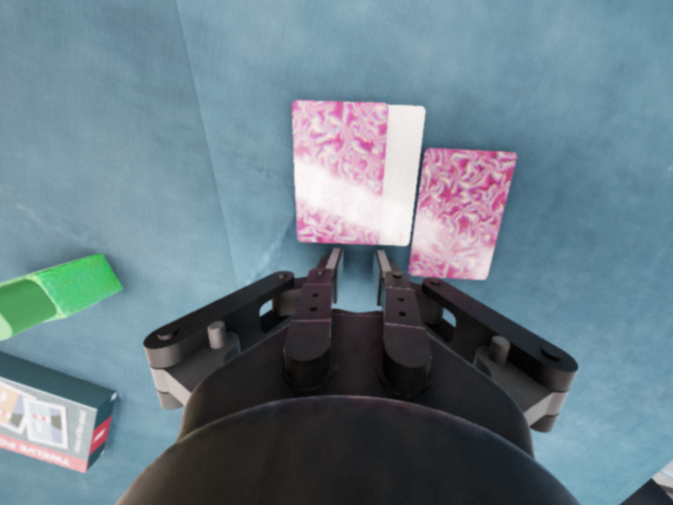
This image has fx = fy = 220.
What three-part shift, in the hand's frame, reaches the pink patterned rectangle near (464, 177), in cm? Reply in plain English.
Answer:
6.7 cm to the right, 5.9 cm up and 0.6 cm forward in the hand's frame.
Approach-axis distance from fingertips to the white card near (407, 156), please. (Unit: cm) Reply in plain English.
Answer:
Around 0.6 cm to go.
What distance is the point at (253, 218) from the robot's fingertips, in cm? Reply in plain English.
Answer:
8.0 cm away.
Which side would I find the white card near (407, 156) on relative to my fingers, left or right? Reply in plain English.
Answer:
Right, I think.
